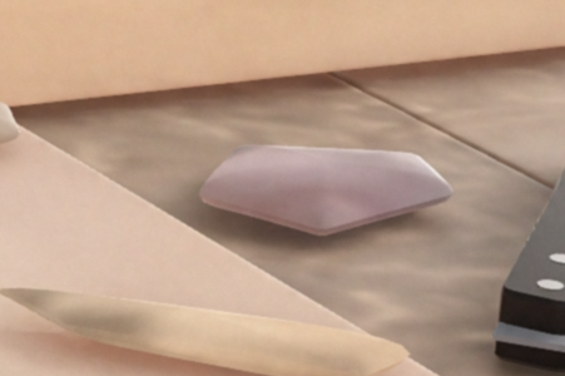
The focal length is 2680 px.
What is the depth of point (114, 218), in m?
0.415
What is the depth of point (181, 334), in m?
0.355
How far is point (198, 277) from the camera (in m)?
0.392
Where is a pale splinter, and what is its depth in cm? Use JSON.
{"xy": [127, 329], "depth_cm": 35.7}
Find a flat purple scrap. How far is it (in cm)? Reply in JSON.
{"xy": [292, 179], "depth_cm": 52.6}
